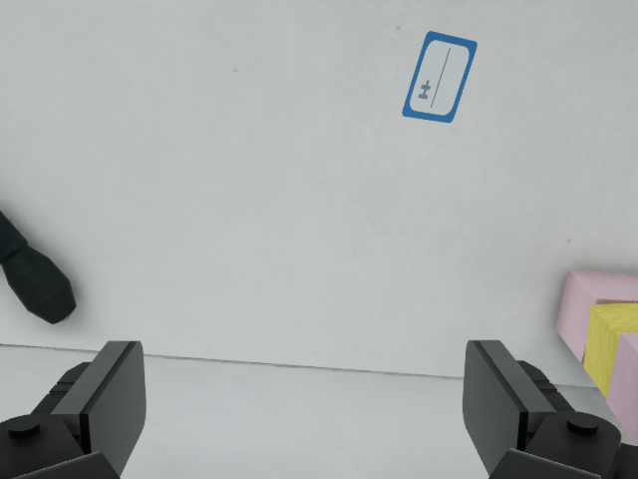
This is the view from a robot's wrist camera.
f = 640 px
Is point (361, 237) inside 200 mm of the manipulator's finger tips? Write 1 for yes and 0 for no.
1

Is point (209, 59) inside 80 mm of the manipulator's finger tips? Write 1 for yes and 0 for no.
0

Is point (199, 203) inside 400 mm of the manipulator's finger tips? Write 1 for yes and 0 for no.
1

